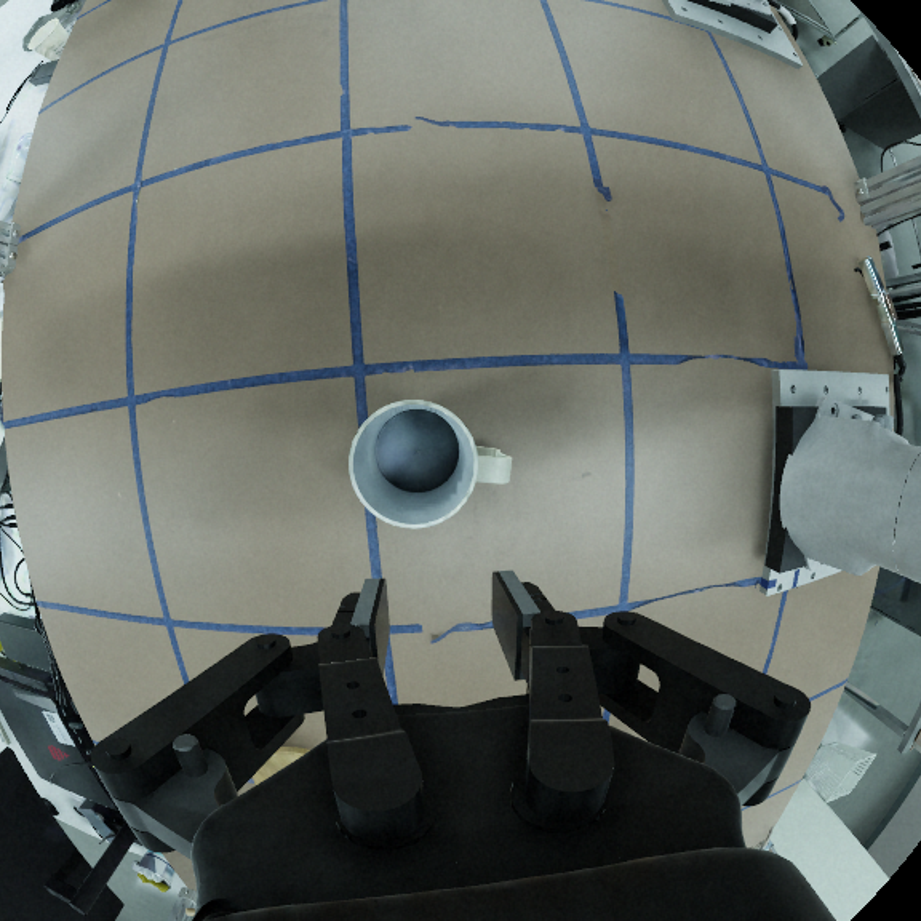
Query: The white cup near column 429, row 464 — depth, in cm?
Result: Measured from the camera, the white cup near column 429, row 464 is 36.7 cm away.
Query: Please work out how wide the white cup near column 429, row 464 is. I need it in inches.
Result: The white cup near column 429, row 464 has a width of 3.3 in.
